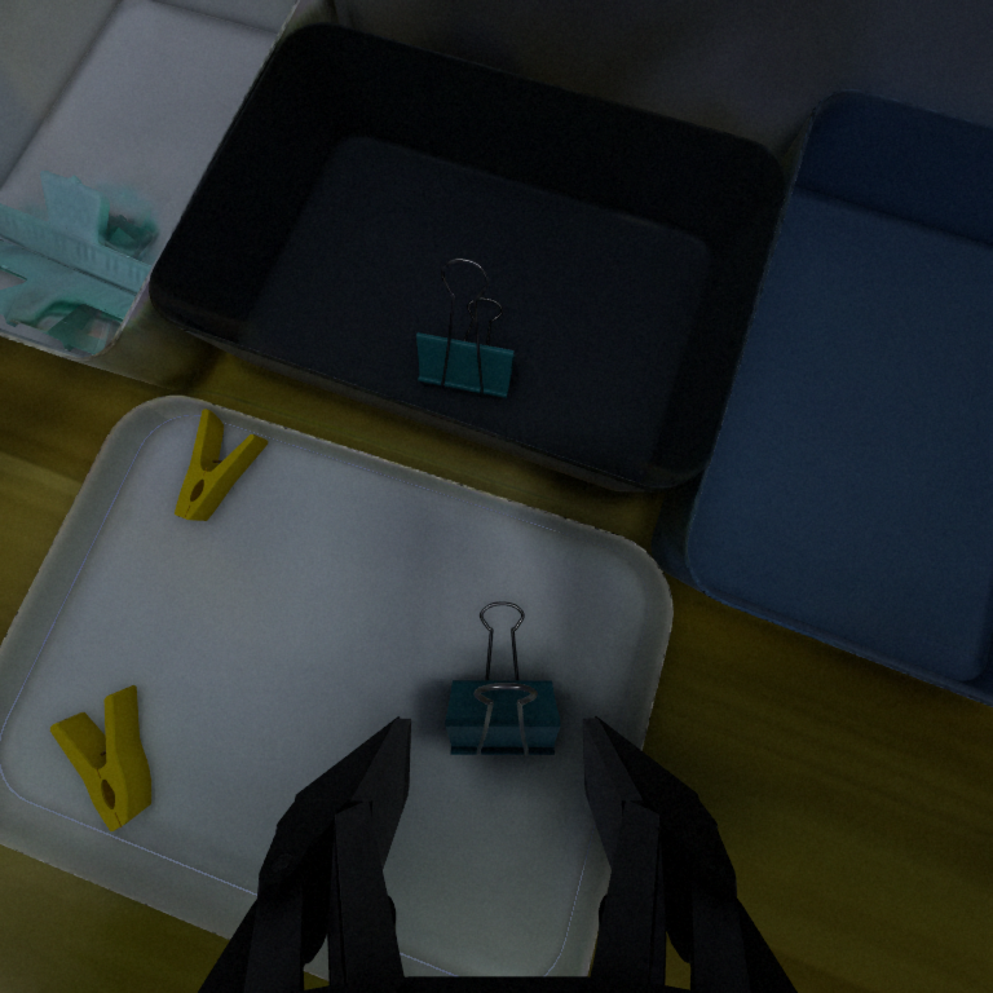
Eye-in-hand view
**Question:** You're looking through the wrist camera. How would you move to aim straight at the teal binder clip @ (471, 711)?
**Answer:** The planar move that aligns the end effector with the teal binder clip @ (471, 711) is 1.1 centimeters left and 0.7 centimeters up.

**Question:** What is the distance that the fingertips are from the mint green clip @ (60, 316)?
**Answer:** The gap from the gripper tips to the mint green clip @ (60, 316) is around 30.9 centimeters.

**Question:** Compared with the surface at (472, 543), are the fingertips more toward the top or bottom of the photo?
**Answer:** The fingertips are nearer the bottom of the photo than the surface at (472, 543).

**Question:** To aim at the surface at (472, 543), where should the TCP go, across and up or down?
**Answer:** The gripper is lined up with the surface at (472, 543) once it moves 1.3 centimeters left and 8.1 centimeters up.

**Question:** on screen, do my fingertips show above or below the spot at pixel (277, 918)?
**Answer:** The fingertips appear above the spot at pixel (277, 918) in the 2D image.

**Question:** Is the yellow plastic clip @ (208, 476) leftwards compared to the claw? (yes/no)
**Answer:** yes

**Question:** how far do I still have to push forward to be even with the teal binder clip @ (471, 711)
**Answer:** The remaining forward travel before the fingers are even with the teal binder clip @ (471, 711) is 0.9 centimeters.

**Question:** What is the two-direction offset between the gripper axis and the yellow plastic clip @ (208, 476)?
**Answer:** To center the yellow plastic clip @ (208, 476) on the tool axis, the gripper moves 15.1 centimeters left and 11.6 centimeters up.

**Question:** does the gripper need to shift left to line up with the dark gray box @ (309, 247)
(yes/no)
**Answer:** yes

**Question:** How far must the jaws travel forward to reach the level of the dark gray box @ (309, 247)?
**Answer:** The approach depth from the fingertips to the dark gray box @ (309, 247) is about 2.8 centimeters.

